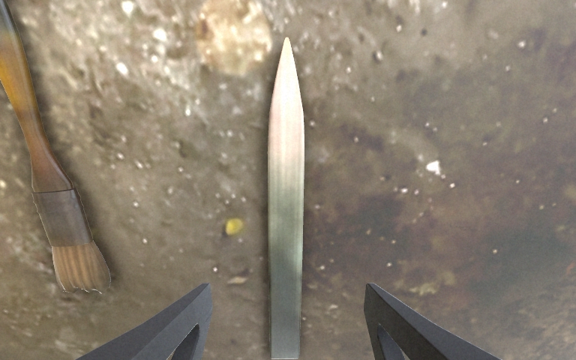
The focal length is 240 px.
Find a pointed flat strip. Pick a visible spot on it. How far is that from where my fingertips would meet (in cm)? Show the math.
Where the fingertips would meet: pixel (288, 295), depth ≈ 10.1 cm
Pointed flat strip: pixel (283, 99), depth ≈ 13.4 cm
Ahead = object depth − fingertip depth = 13.4 − 10.1 = 3.3 cm
Right of the fingertips ≈ -0.2 cm
Down from the fingertips ≈ -9.2 cm
Distance = √(ahead² + right² + down²) = √(3.3² + (-0.2)² + (-9.2)²) = 9.8 cm
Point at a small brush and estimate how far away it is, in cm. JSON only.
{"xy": [84, 258], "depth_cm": 15.2}
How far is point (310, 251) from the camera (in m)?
0.167
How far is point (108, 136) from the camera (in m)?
0.143
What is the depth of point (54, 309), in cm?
17.6
